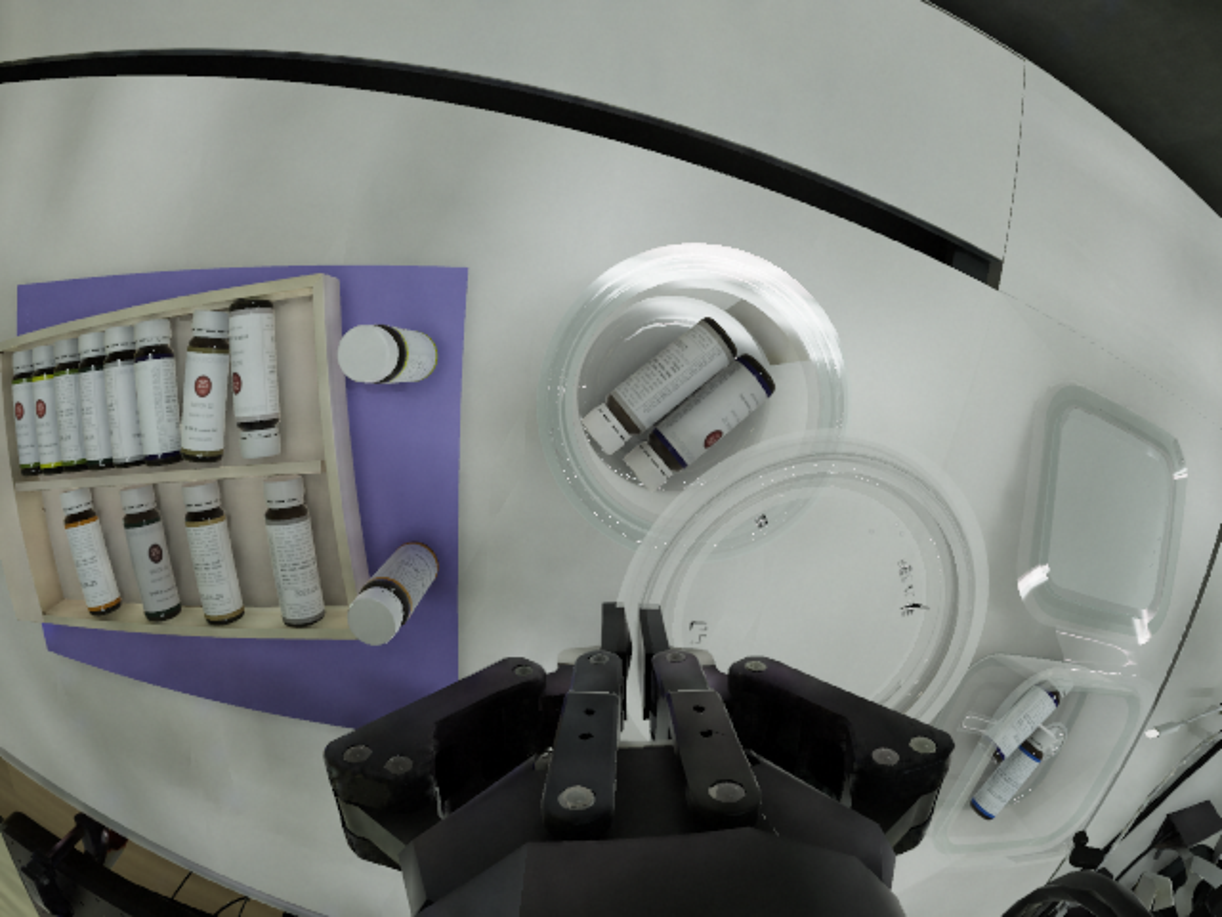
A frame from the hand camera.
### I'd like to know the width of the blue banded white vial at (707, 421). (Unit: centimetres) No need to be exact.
2 centimetres

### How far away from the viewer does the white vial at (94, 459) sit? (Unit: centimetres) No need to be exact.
26 centimetres

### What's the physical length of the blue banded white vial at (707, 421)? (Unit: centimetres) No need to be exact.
6 centimetres

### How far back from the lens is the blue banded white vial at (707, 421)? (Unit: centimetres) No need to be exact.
28 centimetres

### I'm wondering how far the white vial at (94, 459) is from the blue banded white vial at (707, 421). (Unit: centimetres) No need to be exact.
34 centimetres

